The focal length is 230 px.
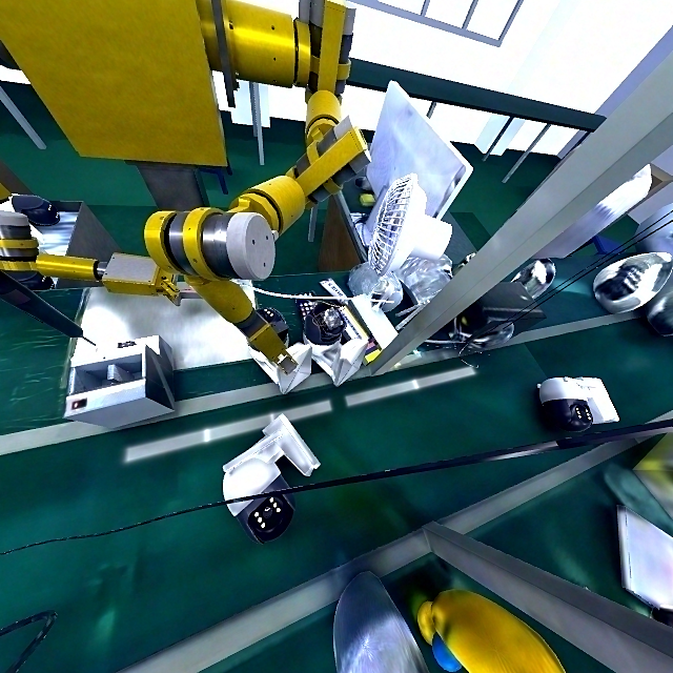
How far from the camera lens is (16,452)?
1.607 ft

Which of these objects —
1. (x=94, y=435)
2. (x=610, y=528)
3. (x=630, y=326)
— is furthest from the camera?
(x=630, y=326)

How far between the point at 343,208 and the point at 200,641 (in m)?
1.419

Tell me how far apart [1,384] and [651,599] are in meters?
1.695

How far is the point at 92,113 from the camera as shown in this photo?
17.49 inches

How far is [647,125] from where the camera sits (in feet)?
0.586

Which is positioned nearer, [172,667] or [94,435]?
[172,667]

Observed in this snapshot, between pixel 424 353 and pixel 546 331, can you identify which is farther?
pixel 546 331

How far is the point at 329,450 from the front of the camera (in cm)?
61.3

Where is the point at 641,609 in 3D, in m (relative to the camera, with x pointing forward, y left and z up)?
(0.583, -0.785, -0.701)

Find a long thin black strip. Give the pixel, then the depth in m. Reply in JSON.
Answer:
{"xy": [620, 434], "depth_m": 0.030}

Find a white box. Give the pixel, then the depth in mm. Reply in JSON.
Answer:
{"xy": [652, 572], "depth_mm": 610}

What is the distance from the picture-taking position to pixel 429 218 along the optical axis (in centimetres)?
36.0

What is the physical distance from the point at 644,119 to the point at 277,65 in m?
0.611

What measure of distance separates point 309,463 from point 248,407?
0.234m

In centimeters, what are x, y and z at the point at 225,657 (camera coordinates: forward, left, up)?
(41.5, 20.3, -58.7)

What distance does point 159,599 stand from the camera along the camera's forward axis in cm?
43.4

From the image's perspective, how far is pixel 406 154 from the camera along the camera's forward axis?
82.7 cm

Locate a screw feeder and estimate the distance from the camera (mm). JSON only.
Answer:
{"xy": [106, 392], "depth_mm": 441}

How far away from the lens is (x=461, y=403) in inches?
29.81
